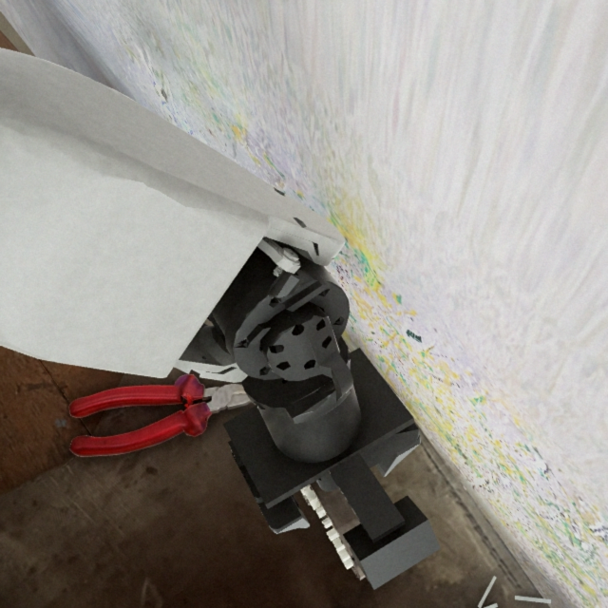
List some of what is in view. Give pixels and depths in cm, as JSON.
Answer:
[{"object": "red pliers", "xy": [227, 393], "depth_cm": 67.0}]

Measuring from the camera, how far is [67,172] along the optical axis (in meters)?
0.243

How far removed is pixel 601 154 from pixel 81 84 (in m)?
0.202

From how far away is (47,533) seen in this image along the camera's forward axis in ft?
2.088

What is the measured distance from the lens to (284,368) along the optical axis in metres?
0.341

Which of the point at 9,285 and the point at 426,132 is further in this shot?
the point at 426,132

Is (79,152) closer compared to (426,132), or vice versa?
(79,152)

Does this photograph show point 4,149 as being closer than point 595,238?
Yes

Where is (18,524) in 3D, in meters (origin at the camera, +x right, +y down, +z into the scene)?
(-0.253, 0.196, 0.641)

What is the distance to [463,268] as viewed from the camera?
0.400 meters

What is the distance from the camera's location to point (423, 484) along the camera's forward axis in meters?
0.638

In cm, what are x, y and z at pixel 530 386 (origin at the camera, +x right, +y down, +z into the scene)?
(13.0, 4.7, 41.6)

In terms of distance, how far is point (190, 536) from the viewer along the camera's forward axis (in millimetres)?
629

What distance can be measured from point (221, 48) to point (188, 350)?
0.270 metres

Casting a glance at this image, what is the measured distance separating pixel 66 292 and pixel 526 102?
18.6 centimetres

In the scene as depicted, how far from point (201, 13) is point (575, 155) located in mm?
337

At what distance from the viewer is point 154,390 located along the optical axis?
0.667 metres

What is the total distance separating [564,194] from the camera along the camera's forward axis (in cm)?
28.5
